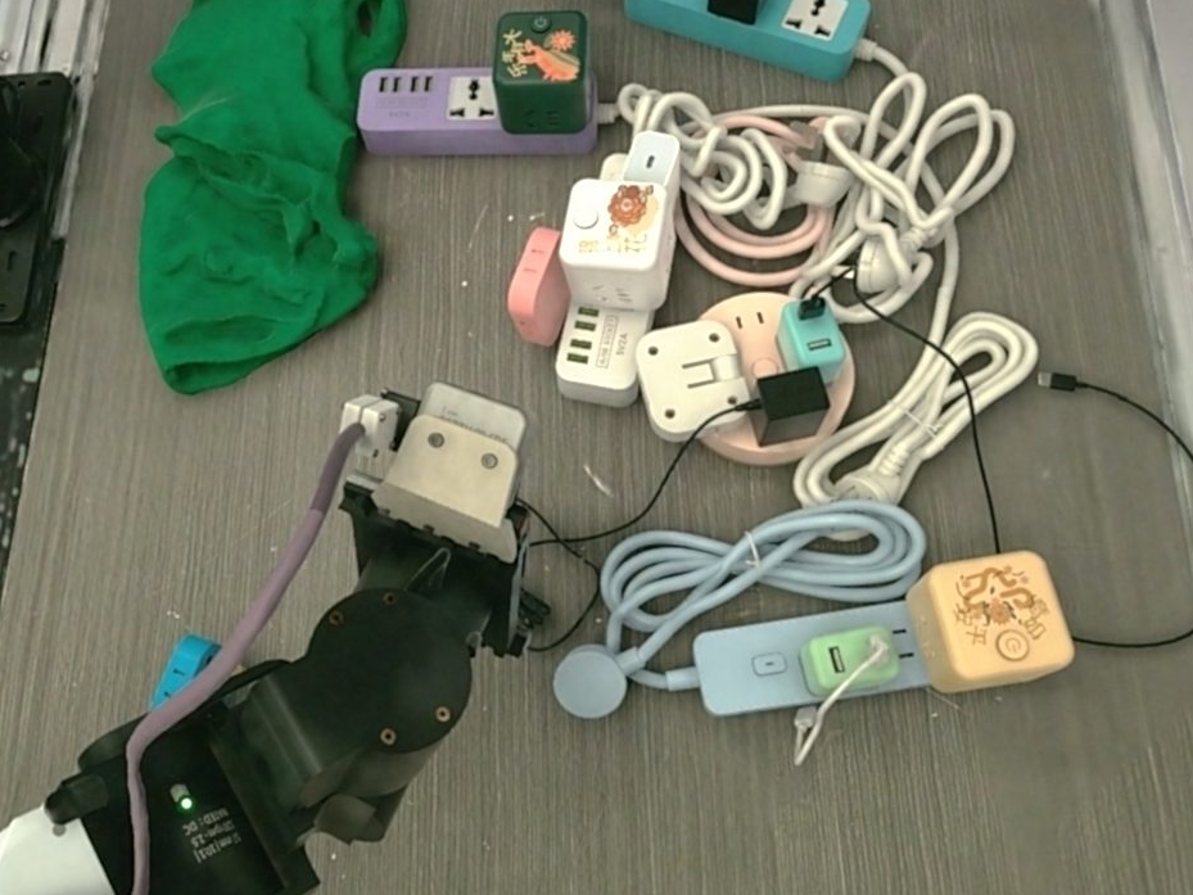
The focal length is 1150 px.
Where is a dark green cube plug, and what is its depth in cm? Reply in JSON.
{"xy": [550, 73], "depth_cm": 69.7}
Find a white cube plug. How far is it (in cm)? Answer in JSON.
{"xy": [613, 269], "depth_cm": 64.8}
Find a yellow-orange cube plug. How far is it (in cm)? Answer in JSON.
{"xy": [966, 600], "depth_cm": 55.9}
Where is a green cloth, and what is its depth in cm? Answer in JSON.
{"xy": [274, 209], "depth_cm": 75.1}
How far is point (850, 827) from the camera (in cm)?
61.0
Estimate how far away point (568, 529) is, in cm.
68.9
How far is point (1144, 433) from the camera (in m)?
0.660
